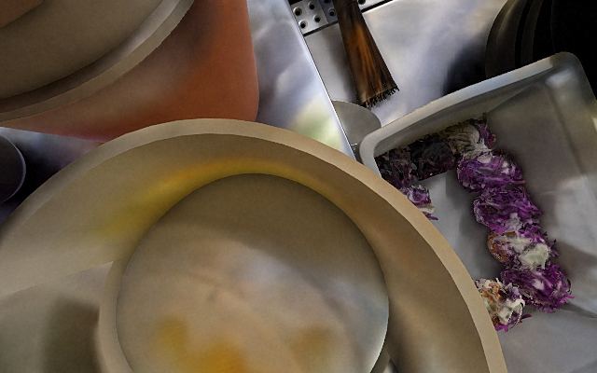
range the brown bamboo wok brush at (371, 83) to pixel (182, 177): 32.5 centimeters
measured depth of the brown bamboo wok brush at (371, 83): 29.6 centimeters
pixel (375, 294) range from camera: 10.1 centimeters
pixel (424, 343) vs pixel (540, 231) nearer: Pixel (424, 343)
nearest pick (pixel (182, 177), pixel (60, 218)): Pixel (60, 218)
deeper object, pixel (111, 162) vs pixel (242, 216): Pixel (242, 216)
